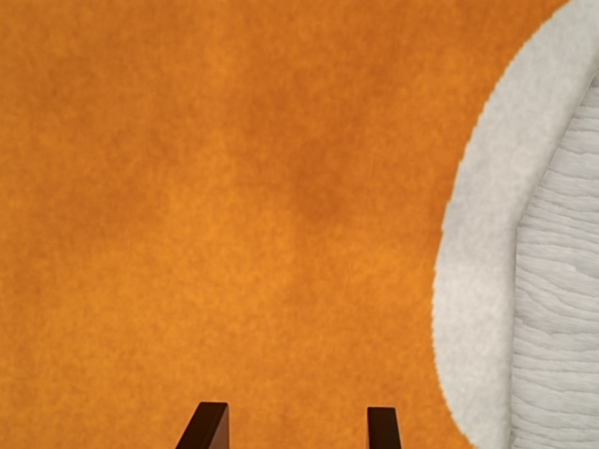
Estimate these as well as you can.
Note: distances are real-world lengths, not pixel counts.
Straight-line distance, pixel column 460, row 111 to pixel column 22, row 208: 137 mm.
Straight-line distance, pixel column 208, row 164 to pixel column 104, row 55: 44 mm.
Straight-line distance, pixel column 497, row 440 to pixel column 220, row 48: 158 mm.
Pixel column 497, row 440 is at a depth of 220 mm.
In this image, the depth of pixel column 208, row 164 is roughly 200 mm.
Looking through the camera, pixel column 220, row 48 is about 194 mm away.
Along the camera's viewing axis, pixel column 460, row 111 is 199 mm out.
The camera depth at pixel column 22, row 208 is 202 mm.
